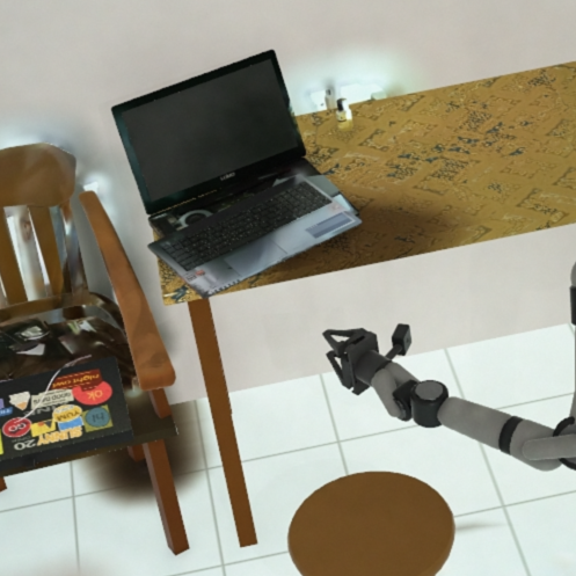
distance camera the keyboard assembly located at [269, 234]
11 ft
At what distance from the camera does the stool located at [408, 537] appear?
10 ft
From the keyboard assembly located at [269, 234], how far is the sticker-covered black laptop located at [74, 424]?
2 ft
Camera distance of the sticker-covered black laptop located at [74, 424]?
11 ft
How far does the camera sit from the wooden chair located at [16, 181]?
12 ft
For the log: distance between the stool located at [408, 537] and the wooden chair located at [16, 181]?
4 ft
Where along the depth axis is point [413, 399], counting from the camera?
9 ft
